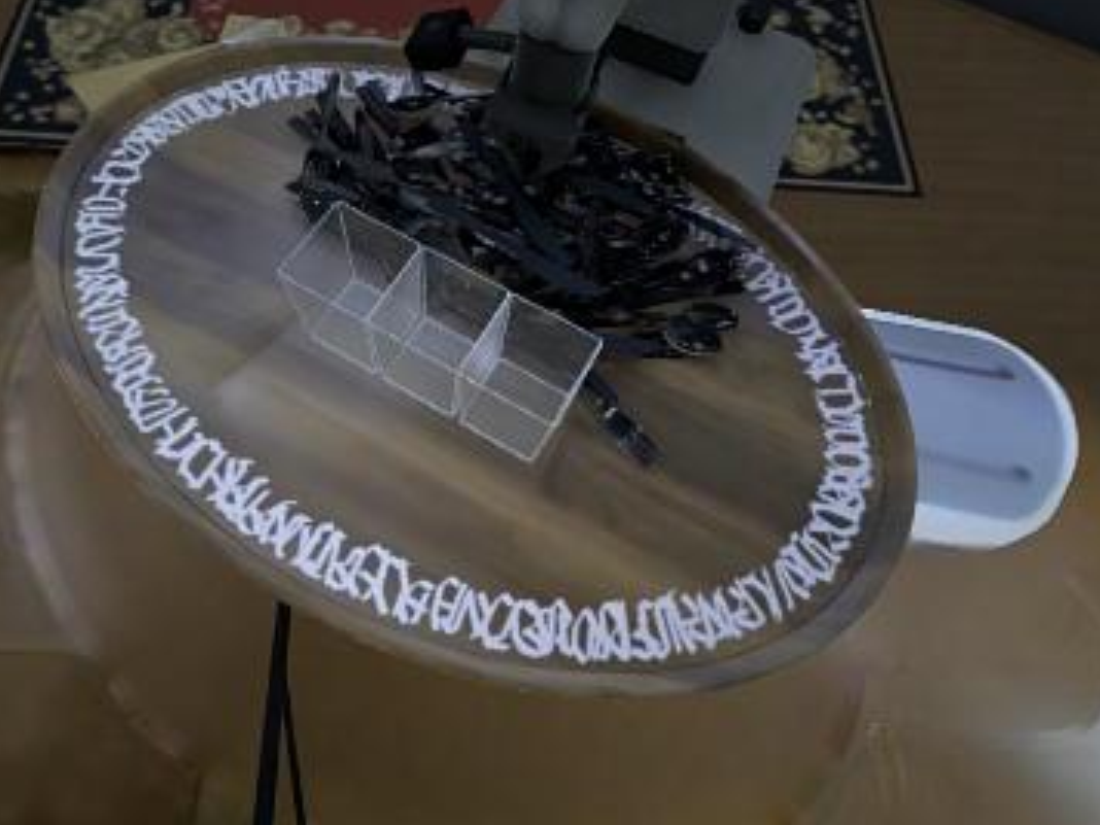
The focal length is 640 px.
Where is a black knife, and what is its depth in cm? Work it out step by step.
Location: (566, 279)
Edge pixels: (426, 201), (596, 296)
Apparent size = √((596 - 426)² + (296 - 201)²) = 195 px
Actual size ≈ 16.6 cm
Distance = focal length · actual size / apparent size = 640 · 16.6 / 195 = 54.5 cm
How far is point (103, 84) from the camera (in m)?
0.840
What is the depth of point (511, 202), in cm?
54.6
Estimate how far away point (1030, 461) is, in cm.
59.2
